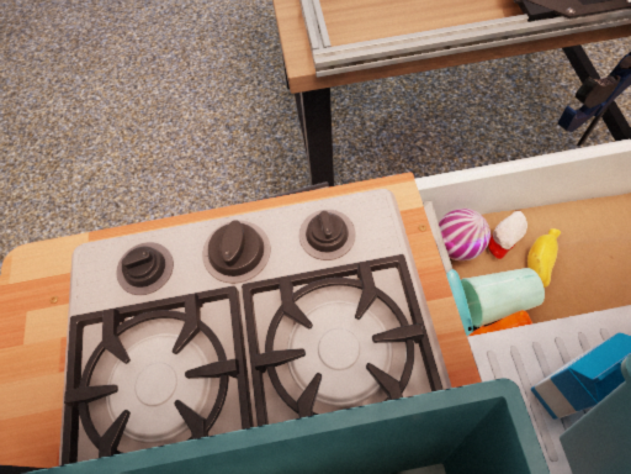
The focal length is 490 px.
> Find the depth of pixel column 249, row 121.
about 119.0 cm
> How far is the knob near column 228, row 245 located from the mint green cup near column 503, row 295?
about 25.2 cm
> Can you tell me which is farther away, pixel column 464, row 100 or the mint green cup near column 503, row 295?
pixel column 464, row 100
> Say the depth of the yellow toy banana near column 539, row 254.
about 48.6 cm
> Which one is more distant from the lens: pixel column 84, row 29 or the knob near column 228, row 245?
pixel column 84, row 29
